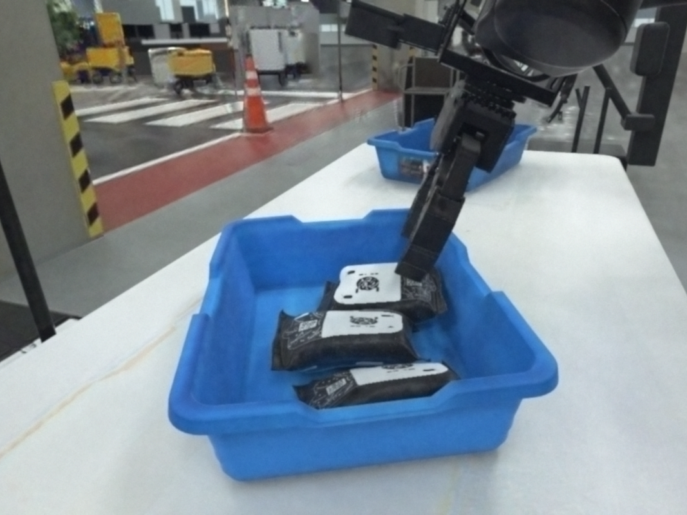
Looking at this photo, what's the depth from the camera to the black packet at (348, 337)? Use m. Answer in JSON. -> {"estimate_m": 0.388}
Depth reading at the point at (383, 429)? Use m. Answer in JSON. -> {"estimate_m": 0.310}
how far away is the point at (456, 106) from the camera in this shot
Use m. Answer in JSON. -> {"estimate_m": 0.380}
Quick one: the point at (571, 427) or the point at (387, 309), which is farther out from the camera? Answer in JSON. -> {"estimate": "point at (387, 309)"}
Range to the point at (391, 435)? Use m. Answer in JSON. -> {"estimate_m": 0.315}
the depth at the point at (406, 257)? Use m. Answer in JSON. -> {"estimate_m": 0.412}
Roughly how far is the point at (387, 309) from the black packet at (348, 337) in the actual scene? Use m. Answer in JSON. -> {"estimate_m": 0.077}
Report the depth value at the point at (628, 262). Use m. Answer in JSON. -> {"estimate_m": 0.614}
